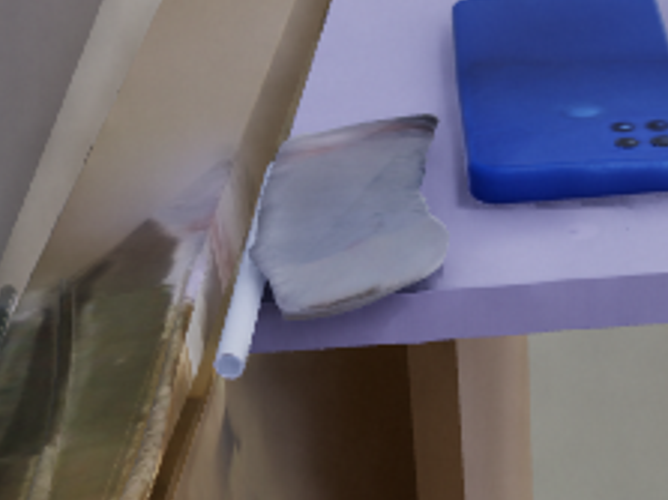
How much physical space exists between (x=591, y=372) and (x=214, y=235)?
1149mm

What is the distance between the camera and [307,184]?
0.630 m

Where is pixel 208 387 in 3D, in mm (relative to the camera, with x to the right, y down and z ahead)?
(-39, 43, 563)

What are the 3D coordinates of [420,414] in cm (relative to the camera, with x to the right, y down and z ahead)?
(3.2, 6.2, 68.2)

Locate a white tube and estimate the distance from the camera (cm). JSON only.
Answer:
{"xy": [244, 330], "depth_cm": 56.5}

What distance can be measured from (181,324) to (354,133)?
0.121m

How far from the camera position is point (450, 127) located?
69.3 centimetres

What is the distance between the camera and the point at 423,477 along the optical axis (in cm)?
69.7

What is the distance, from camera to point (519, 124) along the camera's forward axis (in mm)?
657

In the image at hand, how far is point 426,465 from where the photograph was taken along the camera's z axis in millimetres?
694

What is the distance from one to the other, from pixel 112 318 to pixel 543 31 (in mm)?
233

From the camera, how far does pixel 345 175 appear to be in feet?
2.078

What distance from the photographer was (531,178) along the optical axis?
628 mm

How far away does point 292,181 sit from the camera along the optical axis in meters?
0.632

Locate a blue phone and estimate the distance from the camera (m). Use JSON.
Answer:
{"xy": [570, 127], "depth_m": 0.652}

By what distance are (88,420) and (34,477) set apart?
33 mm
